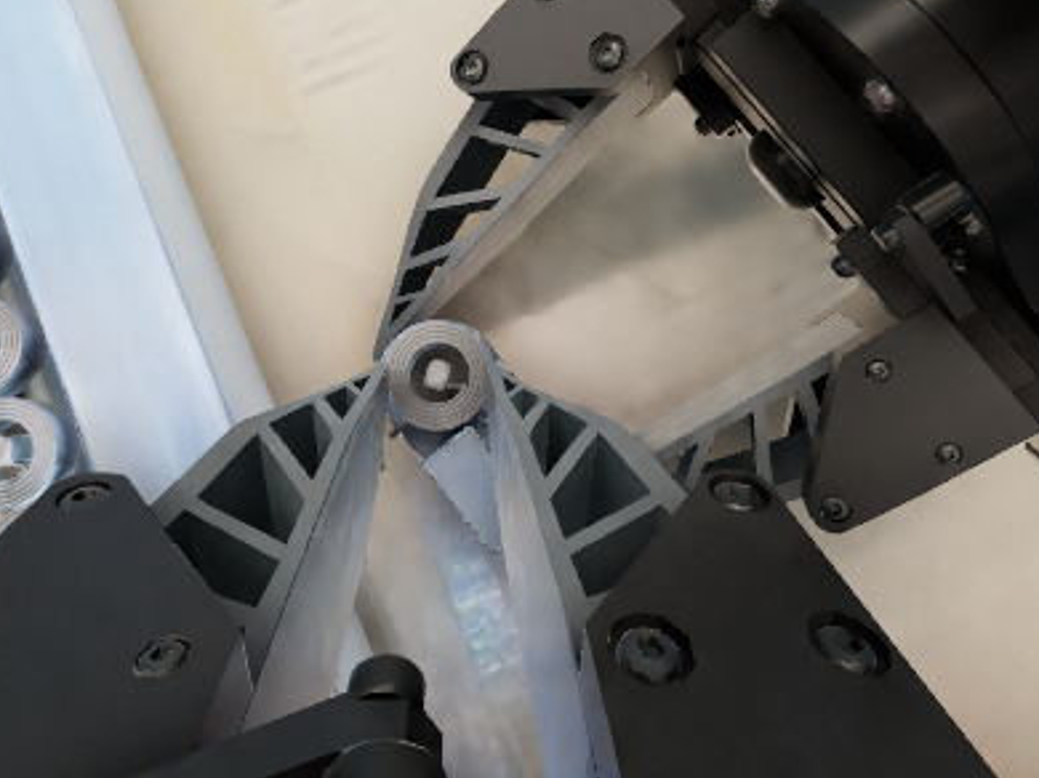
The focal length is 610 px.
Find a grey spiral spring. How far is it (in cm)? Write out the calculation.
Position in the image: (419, 385)
Endpoints: (435, 322), (439, 431)
Apparent span = √((439 - 435)² + (431 - 322)²) = 109 px
Physical span ≈ 2.1 cm
Distance = focal length · physical span / apparent span = 610 · 2.1 / 109 = 11.8 cm
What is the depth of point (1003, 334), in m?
0.092
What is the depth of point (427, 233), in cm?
12.7
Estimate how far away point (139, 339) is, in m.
0.111
